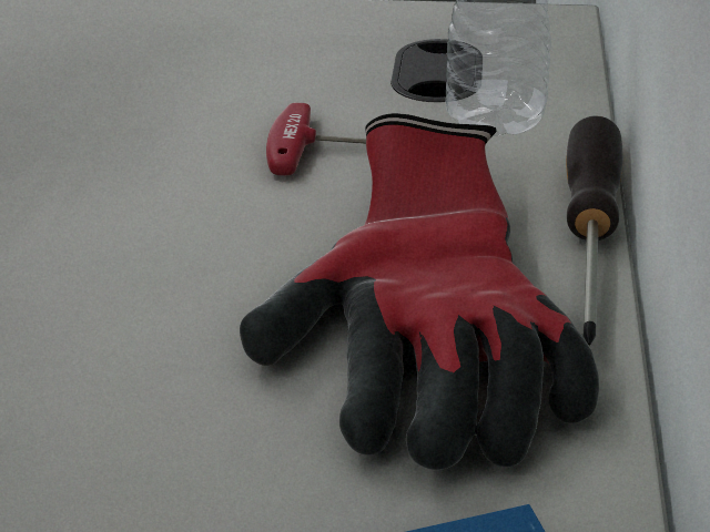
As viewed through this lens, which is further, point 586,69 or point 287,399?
point 586,69

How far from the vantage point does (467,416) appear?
0.534m

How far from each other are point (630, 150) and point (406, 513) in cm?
29.9

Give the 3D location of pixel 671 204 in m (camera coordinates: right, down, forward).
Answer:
(0.139, -0.027, 0.565)

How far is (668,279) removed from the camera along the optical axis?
566 mm

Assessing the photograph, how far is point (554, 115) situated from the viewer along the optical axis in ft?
2.694

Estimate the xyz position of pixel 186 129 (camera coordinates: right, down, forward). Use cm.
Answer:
(-10.6, -8.7, 81.5)

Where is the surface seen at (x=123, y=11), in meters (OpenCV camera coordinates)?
(-0.176, -0.194, 0.981)

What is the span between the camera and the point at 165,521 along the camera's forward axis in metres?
0.523

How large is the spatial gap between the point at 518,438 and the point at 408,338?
82mm

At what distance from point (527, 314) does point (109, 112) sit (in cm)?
36.9

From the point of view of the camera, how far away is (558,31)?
3.064 ft

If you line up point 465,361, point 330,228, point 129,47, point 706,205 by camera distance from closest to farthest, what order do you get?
point 706,205 → point 465,361 → point 330,228 → point 129,47

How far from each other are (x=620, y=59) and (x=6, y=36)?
446 mm

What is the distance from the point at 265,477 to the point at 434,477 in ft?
0.233

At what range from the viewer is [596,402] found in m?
0.559

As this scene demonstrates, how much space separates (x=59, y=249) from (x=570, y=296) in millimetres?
274

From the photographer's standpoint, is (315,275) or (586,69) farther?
(586,69)

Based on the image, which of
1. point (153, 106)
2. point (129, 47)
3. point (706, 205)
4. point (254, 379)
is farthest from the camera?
point (129, 47)

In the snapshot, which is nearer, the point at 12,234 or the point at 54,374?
the point at 54,374

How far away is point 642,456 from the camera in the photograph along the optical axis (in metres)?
0.551

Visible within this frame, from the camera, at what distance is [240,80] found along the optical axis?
0.874 metres

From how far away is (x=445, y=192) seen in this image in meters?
0.688
